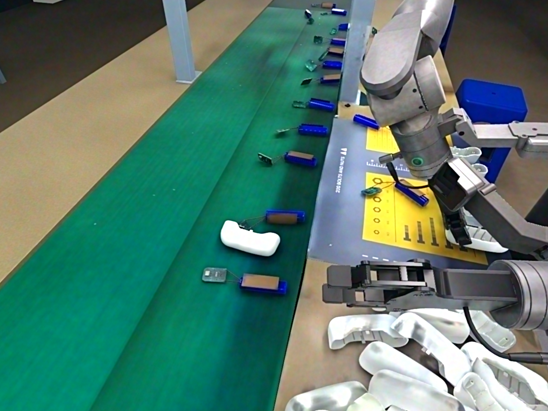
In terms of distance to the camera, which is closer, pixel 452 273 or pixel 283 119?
pixel 452 273

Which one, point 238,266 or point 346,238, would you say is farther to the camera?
point 346,238

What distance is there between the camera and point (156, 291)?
0.491 metres

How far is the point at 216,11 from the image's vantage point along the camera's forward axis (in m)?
1.526

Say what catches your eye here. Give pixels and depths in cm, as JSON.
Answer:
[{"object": "battery", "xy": [264, 280], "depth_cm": 48.3}, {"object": "grey metal post", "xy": [357, 12], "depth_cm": 76.1}, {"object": "white casing", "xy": [359, 323], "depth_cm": 42.1}]

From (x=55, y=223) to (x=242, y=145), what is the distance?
15.60 inches

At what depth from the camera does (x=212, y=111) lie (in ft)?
2.876

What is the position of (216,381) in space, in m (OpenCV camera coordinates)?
(-0.069, 0.211, 0.404)

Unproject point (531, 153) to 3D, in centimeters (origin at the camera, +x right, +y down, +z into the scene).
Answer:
(30.1, -6.1, 39.6)

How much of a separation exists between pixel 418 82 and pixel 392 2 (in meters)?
1.653

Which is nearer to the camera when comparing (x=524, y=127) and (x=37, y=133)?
(x=524, y=127)

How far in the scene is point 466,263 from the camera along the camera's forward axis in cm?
52.9

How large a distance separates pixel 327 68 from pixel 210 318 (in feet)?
2.984

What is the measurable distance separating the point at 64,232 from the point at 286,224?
378 millimetres

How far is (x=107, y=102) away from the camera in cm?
88.4

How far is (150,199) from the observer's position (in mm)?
630

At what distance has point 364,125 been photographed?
2.705 ft

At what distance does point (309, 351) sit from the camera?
0.424 meters
